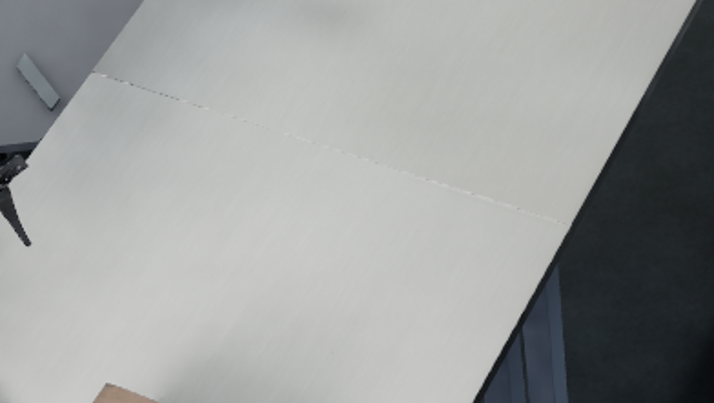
From where this photo was taken, how far away is the surface at (266, 185)? 368 cm
is the surface at (326, 35) further away than 310 cm from cam
Answer yes or no. Yes
Please tell me the depth of the surface at (367, 8) as seen from the camera. 386 cm
Estimate depth: the surface at (255, 19). 387 cm
